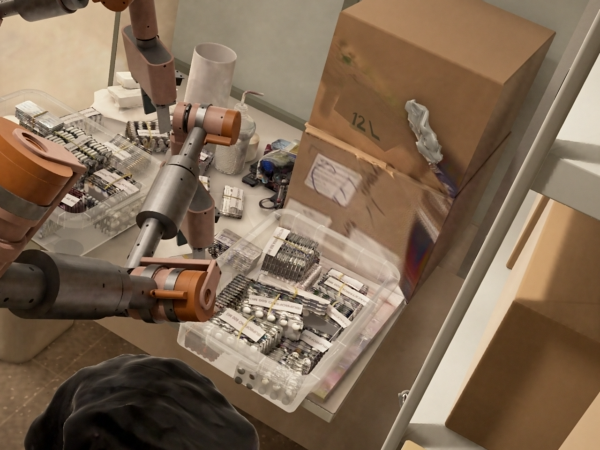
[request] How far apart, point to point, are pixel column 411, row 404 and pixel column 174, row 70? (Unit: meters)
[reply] 1.16
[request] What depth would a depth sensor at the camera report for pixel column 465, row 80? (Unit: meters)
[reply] 1.23
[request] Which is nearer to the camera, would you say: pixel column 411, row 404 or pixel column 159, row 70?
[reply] pixel column 411, row 404
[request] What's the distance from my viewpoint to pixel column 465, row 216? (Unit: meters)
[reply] 1.61
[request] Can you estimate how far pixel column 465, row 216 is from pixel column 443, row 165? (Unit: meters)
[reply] 0.33
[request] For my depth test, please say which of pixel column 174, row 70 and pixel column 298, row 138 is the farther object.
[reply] pixel column 298, row 138
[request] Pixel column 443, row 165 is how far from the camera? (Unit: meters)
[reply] 1.32
